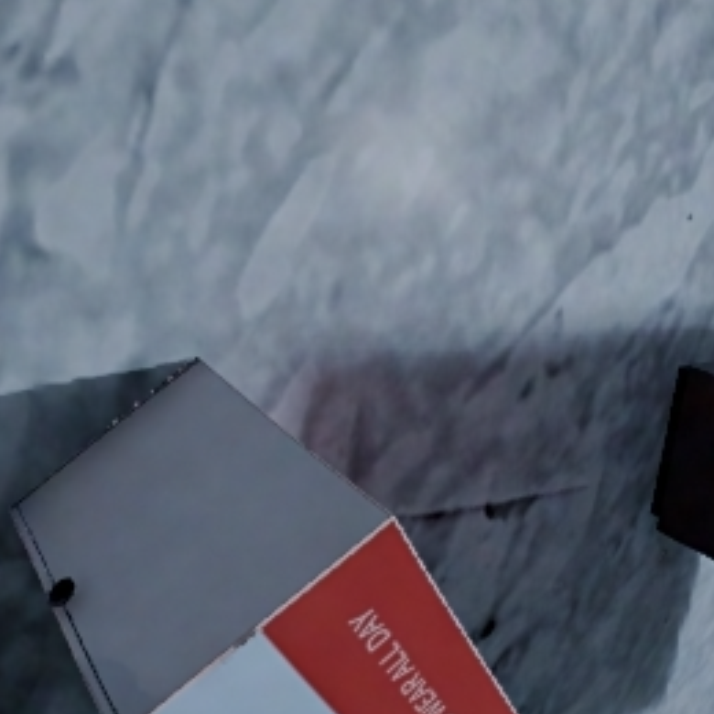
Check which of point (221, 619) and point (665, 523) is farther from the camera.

point (665, 523)

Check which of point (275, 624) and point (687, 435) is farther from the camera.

point (687, 435)

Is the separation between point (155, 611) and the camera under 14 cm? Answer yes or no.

no

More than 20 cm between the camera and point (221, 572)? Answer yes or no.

yes

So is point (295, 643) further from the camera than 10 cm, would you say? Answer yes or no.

yes

